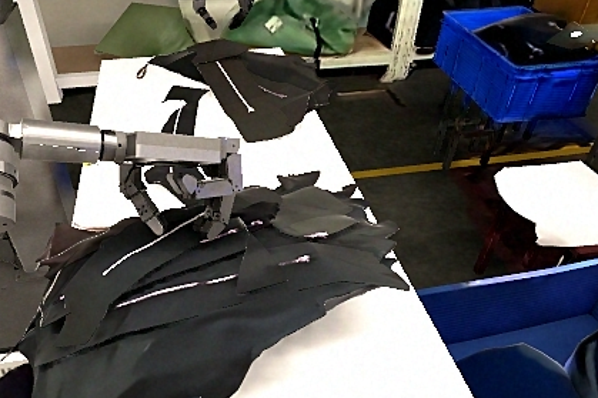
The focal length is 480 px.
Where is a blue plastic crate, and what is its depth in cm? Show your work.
Location: (464, 60)
Edges: (442, 18), (586, 115)
Span in pixels = √((586 − 442)² + (115 − 18)²) = 174 px
Physical span ≈ 65.1 cm
Depth = focal length × physical span / span in pixels = 480 × 65.1 / 174 = 179.6 cm
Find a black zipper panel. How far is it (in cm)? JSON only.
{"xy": [97, 277], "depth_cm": 69.7}
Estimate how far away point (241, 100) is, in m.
1.245
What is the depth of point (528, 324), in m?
1.041
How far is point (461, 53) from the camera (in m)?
1.878
